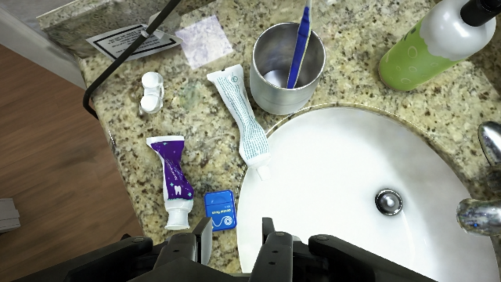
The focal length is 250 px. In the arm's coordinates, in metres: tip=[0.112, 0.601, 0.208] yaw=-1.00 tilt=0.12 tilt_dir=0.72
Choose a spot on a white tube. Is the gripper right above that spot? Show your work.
White tube: pixel (254, 137)
Where the gripper would land: (248, 201)
Gap right in the picture ≈ 0.011 m
Gap up in the picture ≈ 0.091 m
Picture right, in the arm's axes = (cos(yaw), sin(yaw)) = (cos(-1.00), sin(-1.00)) = (0.540, -0.841)
Picture up, in the arm's axes = (-sin(yaw), cos(yaw)) = (0.841, 0.540)
Move = gap right × picture right + gap up × picture up = 0.011 × (0.540, -0.841) + 0.091 × (0.841, 0.540) = (0.082, 0.040) m
Target = tip + move = (0.112, 0.601) + (0.082, 0.040) = (0.194, 0.641) m
Distance to move = √(0.082² + 0.040²) = 0.091 m
Lined up (within 0.02 m)? 0.091 ≥ 0.02, so no
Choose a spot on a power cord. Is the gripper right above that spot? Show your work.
Power cord: pixel (123, 58)
Where the gripper would land: (248, 201)
Gap right in the picture ≈ -0.162 m
Gap up in the picture ≈ 0.193 m
Picture right, in the arm's axes = (cos(yaw), sin(yaw)) = (cos(-1.00), sin(-1.00)) = (0.540, -0.841)
Picture up, in the arm's axes = (-sin(yaw), cos(yaw)) = (0.841, 0.540)
Move = gap right × picture right + gap up × picture up = -0.162 × (0.540, -0.841) + 0.193 × (0.841, 0.540) = (0.075, 0.240) m
Target = tip + move = (0.112, 0.601) + (0.075, 0.240) = (0.187, 0.841) m
Distance to move = √(0.075² + 0.240²) = 0.251 m
Lined up (within 0.02 m)? 0.251 ≥ 0.02, so no
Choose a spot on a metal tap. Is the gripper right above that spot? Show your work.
Metal tap: pixel (484, 216)
Where the gripper would land: (248, 201)
Gap right in the picture ≈ 0.260 m
Gap up in the picture ≈ -0.003 m
Picture right, in the arm's axes = (cos(yaw), sin(yaw)) = (cos(-1.00), sin(-1.00)) = (0.540, -0.841)
Picture up, in the arm's axes = (-sin(yaw), cos(yaw)) = (0.841, 0.540)
Move = gap right × picture right + gap up × picture up = 0.260 × (0.540, -0.841) + (-0.003) × (0.841, 0.540) = (0.138, -0.220) m
Target = tip + move = (0.112, 0.601) + (0.138, -0.220) = (0.250, 0.381) m
Distance to move = √(0.138² + (-0.220)²) = 0.260 m
Lined up (within 0.02 m)? 0.260 ≥ 0.02, so no
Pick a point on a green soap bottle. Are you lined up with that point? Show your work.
Green soap bottle: pixel (441, 23)
Where the gripper would land: (248, 201)
Gap right in the picture ≈ 0.202 m
Gap up in the picture ≈ 0.193 m
Picture right, in the arm's axes = (cos(yaw), sin(yaw)) = (cos(-1.00), sin(-1.00)) = (0.540, -0.841)
Picture up, in the arm's axes = (-sin(yaw), cos(yaw)) = (0.841, 0.540)
Move = gap right × picture right + gap up × picture up = 0.202 × (0.540, -0.841) + 0.193 × (0.841, 0.540) = (0.271, -0.066) m
Target = tip + move = (0.112, 0.601) + (0.271, -0.066) = (0.383, 0.535) m
Distance to move = √(0.271² + (-0.066)²) = 0.279 m
Lined up (within 0.02 m)? 0.279 ≥ 0.02, so no
